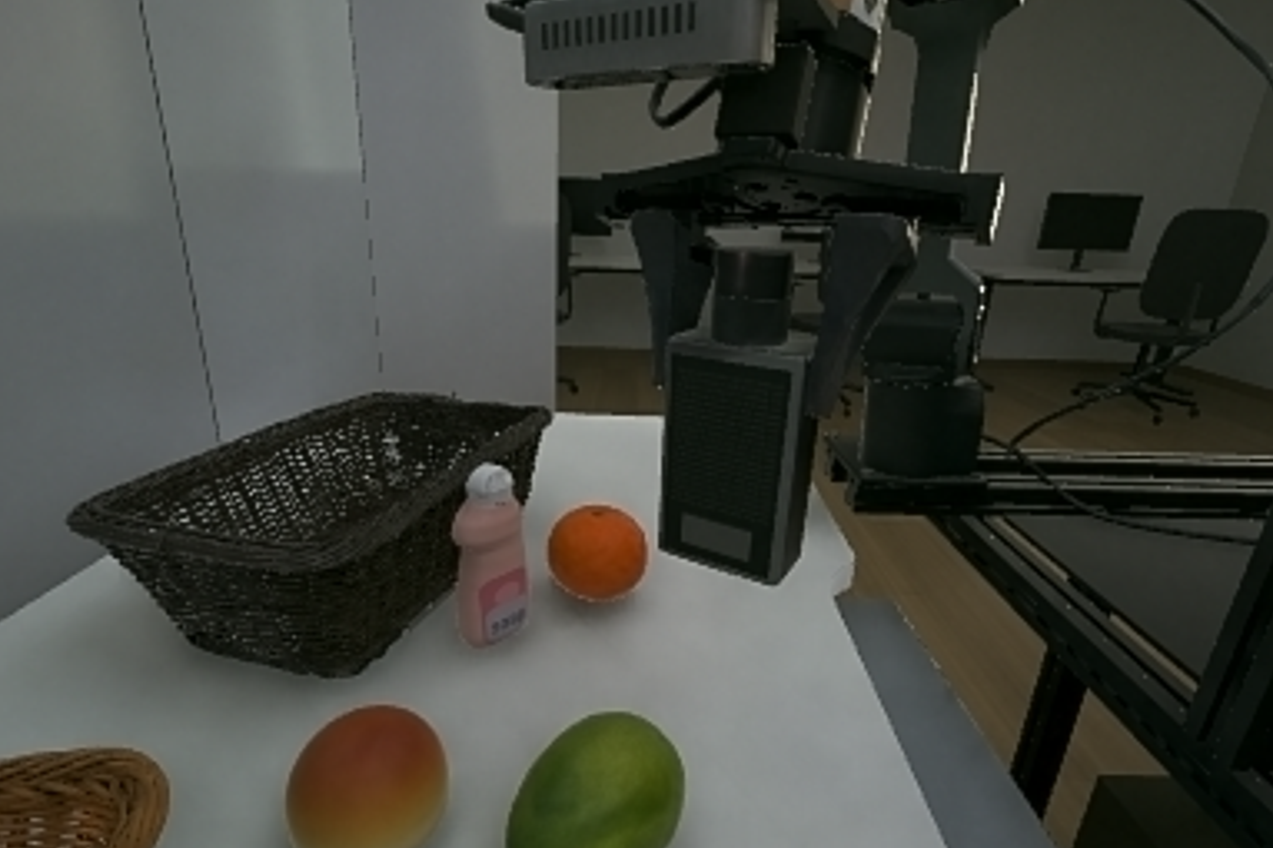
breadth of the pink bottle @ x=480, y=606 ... 4.3 cm
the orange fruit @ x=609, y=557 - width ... 6.9 cm
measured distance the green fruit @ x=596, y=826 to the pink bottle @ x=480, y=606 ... 18.8 cm
